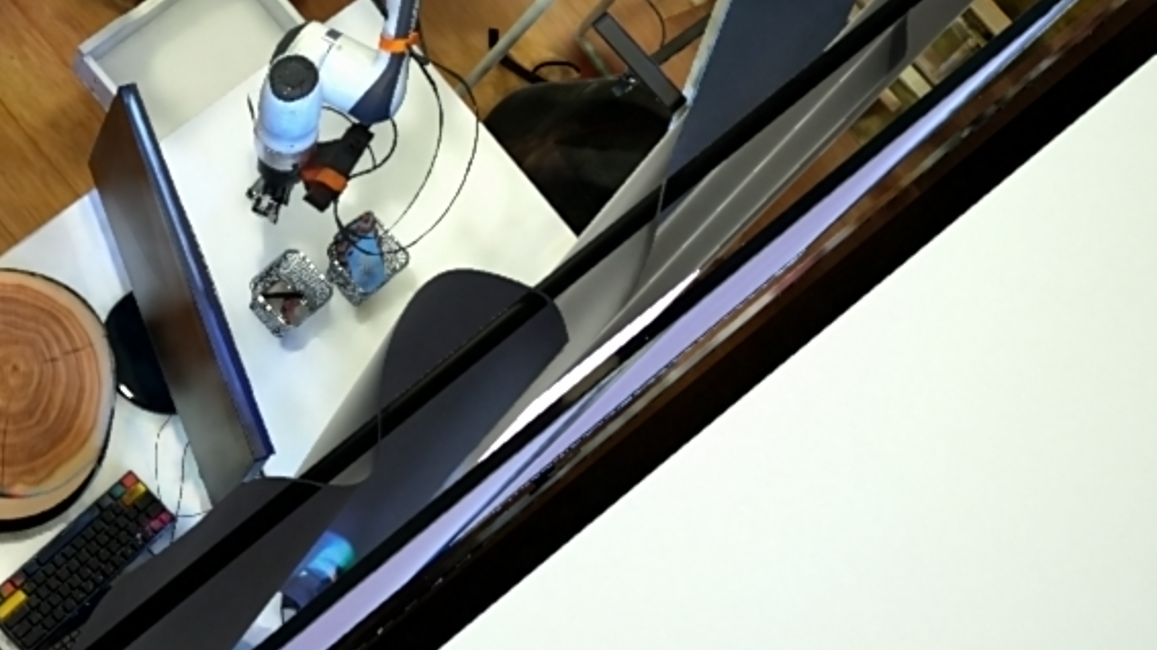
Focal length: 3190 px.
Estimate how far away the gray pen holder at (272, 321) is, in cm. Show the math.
Actual span ≈ 12.1 cm
Edges: (257, 316), (316, 265)
Span in the image = sqrt((316 - 257)^2 + (316 - 265)^2) = 78 px
Depth = focal length * actual span / span in the image = 3190 * 12.1 / 78 = 494.9 cm
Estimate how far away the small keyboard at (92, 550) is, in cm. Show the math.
Actual span ≈ 29.3 cm
Edges: (2, 631), (155, 495)
Span in the image = sqrt((155 - 2)^2 + (631 - 495)^2) = 205 px
Depth = focal length * actual span / span in the image = 3190 * 29.3 / 205 = 455.9 cm
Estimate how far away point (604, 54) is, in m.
5.838
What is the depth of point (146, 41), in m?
5.003
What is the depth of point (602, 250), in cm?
299.0
